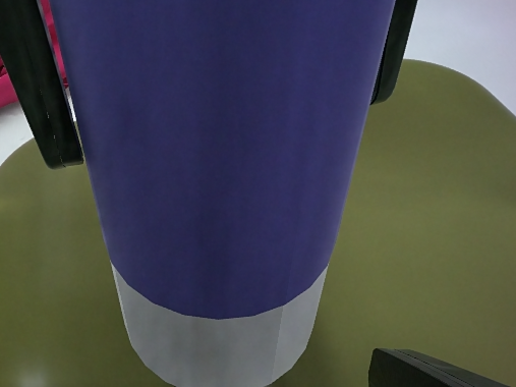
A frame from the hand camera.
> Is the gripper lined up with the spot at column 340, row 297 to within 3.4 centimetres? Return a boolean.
false
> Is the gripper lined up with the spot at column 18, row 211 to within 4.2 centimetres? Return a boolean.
false
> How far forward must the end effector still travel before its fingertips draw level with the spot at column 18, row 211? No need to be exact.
10 centimetres
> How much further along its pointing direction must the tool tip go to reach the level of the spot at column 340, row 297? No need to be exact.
5 centimetres
